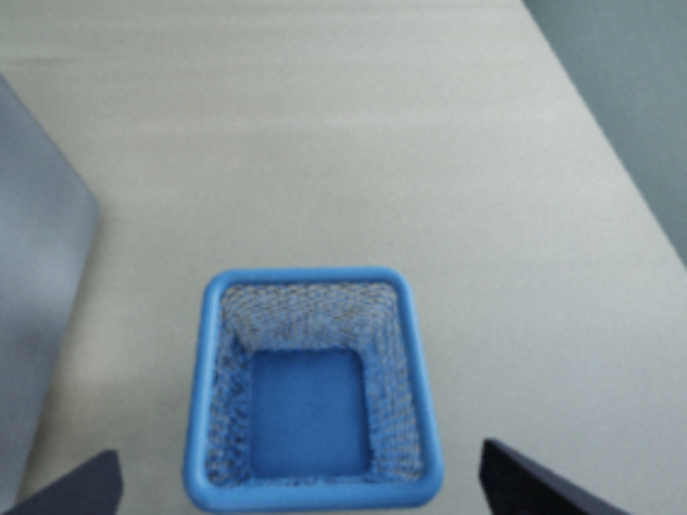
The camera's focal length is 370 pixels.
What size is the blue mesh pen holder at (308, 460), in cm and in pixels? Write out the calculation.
True size ≈ 7.7 cm
Edge pixels: (308, 268), (314, 512)
Size in pixels = √((314 - 308)² + (512 - 268)²) = 244 px
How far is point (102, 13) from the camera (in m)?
0.407
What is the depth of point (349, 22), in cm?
40.0
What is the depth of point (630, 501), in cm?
19.0
